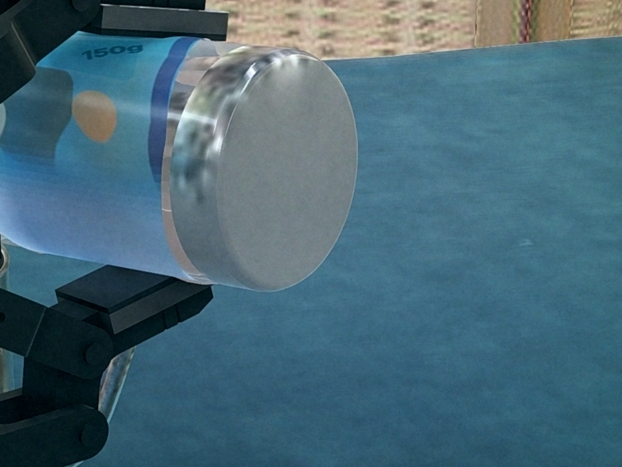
1. Does the spot at (210, 96) lie beyond 23cm of the camera?
yes
2. Guess how far the spot at (3, 274) is from the lens. Report lengths in centimetres.
60.2
3. what depth is the spot at (264, 227) at
Report lengths in centimetres.
51.6
4. How far is the spot at (6, 365) from me, looking through this camera? Report lengths in centimetres.
60.9
